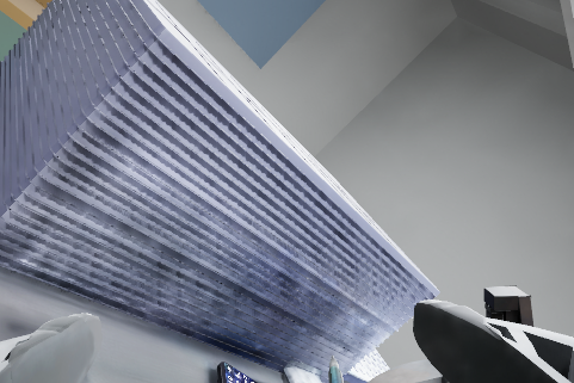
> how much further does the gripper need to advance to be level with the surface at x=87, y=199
0.245 meters.
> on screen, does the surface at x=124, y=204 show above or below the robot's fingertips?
Above.
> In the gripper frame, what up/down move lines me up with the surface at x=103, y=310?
Down 0.125 meters.
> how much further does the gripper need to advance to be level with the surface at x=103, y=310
0.282 meters.
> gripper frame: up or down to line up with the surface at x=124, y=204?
Down.
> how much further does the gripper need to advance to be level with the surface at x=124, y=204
0.260 meters.
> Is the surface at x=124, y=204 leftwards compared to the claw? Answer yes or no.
Yes.
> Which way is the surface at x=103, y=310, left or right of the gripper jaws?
Left.
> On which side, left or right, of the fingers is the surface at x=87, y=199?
Left.
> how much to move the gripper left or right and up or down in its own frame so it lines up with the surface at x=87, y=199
Left 0.131 meters, down 0.016 meters.
